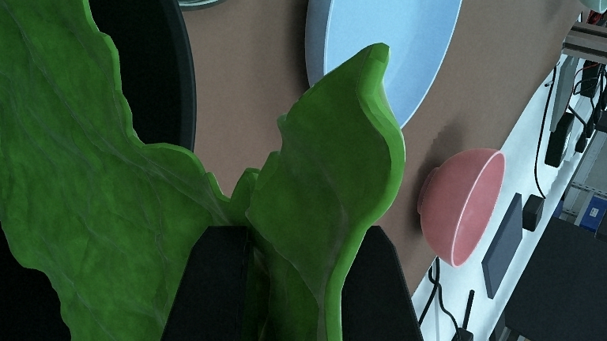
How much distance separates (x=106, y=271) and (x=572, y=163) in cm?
168.8

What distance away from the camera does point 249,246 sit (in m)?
0.082

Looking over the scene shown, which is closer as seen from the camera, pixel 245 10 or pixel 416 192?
pixel 245 10

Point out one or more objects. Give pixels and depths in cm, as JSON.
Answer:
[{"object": "pink bowl", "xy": [457, 208], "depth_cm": 61.5}, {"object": "black adapter", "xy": [535, 212], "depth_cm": 124.3}]

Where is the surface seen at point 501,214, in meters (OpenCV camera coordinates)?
(0.348, 0.077, 1.107)

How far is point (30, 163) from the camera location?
155 millimetres

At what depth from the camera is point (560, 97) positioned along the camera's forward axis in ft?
3.751

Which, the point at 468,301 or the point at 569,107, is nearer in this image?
the point at 468,301

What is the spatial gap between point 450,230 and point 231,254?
1.854 ft

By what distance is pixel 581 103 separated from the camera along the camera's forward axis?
1.366 m

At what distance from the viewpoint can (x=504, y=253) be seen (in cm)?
120.0

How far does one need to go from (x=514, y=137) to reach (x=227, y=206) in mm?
963

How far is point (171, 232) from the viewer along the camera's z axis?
4.45 inches

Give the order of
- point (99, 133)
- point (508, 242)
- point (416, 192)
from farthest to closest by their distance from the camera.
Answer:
point (508, 242), point (416, 192), point (99, 133)

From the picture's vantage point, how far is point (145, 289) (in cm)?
13.6

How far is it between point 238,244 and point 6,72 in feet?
0.282

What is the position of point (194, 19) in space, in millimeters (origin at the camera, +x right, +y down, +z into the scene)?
(-52, -73, 304)

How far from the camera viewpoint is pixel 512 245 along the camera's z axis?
1240 millimetres
